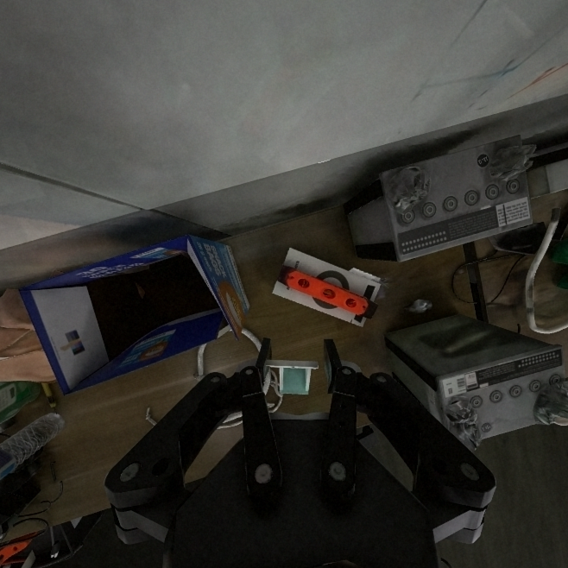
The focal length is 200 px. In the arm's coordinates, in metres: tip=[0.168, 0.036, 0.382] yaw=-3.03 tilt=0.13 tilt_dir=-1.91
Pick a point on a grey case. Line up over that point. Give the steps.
Grey case: at (443, 215)
Where the gripper would land: (288, 287)
Gap right in the picture ≈ 0.238 m
Gap up in the picture ≈ 0.137 m
Picture right, in the arm's axes = (cos(yaw), sin(yaw)) = (cos(-3.03), sin(-3.03)) = (-0.994, -0.111)
Picture up, in the arm's axes = (-sin(yaw), cos(yaw)) = (0.111, -0.994)
Move = gap right × picture right + gap up × picture up = 0.238 × (-0.994, -0.111) + 0.137 × (0.111, -0.994) = (-0.221, -0.163) m
New position = tip + move = (0.168, 0.036) + (-0.221, -0.163) = (-0.053, -0.127) m
Length of the move = √((-0.221)² + (-0.163)²) = 0.275 m
Lined up to begin with (within 0.02 m)? 0.275 ≥ 0.02, so no
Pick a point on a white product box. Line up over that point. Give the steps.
White product box: at (326, 274)
Where the gripper would land: (288, 287)
Gap right in the picture ≈ 0.087 m
Gap up in the picture ≈ 0.030 m
Picture right, in the arm's axes = (cos(yaw), sin(yaw)) = (cos(-3.03), sin(-3.03)) = (-0.994, -0.111)
Picture up, in the arm's axes = (-sin(yaw), cos(yaw)) = (0.111, -0.994)
Move = gap right × picture right + gap up × picture up = 0.087 × (-0.994, -0.111) + 0.030 × (0.111, -0.994) = (-0.083, -0.039) m
New position = tip + move = (0.168, 0.036) + (-0.083, -0.039) = (0.085, -0.003) m
Length of the move = √((-0.083)² + (-0.039)²) = 0.092 m
Lined up to begin with (within 0.02 m)? 0.092 ≥ 0.02, so no
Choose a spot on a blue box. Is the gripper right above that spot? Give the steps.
Blue box: at (70, 313)
Where the gripper would land: (288, 287)
Gap right in the picture ≈ -0.337 m
Gap up in the picture ≈ -0.014 m
Picture right, in the arm's axes = (cos(yaw), sin(yaw)) = (cos(-3.03), sin(-3.03)) = (-0.994, -0.111)
Picture up, in the arm's axes = (-sin(yaw), cos(yaw)) = (0.111, -0.994)
Move = gap right × picture right + gap up × picture up = -0.337 × (-0.994, -0.111) + (-0.014) × (0.111, -0.994) = (0.333, 0.051) m
New position = tip + move = (0.168, 0.036) + (0.333, 0.051) = (0.501, 0.087) m
Length of the move = √(0.333² + 0.051²) = 0.337 m
Lined up (within 0.02 m)? 0.337 ≥ 0.02, so no
